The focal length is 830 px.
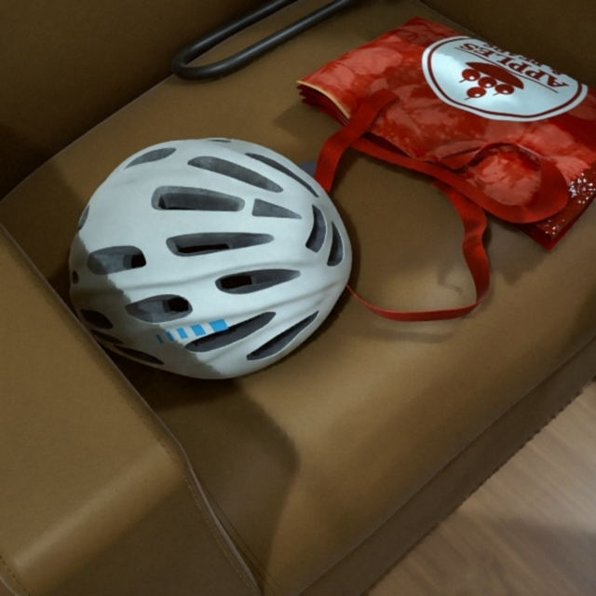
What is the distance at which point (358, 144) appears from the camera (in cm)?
76.7

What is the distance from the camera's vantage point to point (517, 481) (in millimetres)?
1095

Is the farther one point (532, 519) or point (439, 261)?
point (532, 519)

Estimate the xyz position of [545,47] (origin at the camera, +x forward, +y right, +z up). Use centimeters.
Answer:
(86.4, 25.6, 26.0)

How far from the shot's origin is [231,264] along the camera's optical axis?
0.62 meters

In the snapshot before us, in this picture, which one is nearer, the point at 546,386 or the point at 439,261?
the point at 439,261

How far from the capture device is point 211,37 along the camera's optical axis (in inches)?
38.23

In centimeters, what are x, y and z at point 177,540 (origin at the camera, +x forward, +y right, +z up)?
(47.7, -6.9, -13.9)

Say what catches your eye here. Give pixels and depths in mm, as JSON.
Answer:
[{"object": "white bike helmet", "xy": [281, 228], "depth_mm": 636}, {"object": "red bag", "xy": [521, 163], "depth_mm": 745}]

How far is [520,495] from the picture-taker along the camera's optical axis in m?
1.08

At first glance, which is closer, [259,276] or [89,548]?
[89,548]

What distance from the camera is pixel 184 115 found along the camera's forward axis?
0.88 meters

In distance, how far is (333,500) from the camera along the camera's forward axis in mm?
687

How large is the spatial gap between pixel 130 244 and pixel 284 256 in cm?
11.9

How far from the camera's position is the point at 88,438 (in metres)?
0.43

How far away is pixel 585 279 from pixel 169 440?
0.47 metres

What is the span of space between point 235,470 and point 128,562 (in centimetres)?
22.1

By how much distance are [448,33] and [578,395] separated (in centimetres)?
54.0
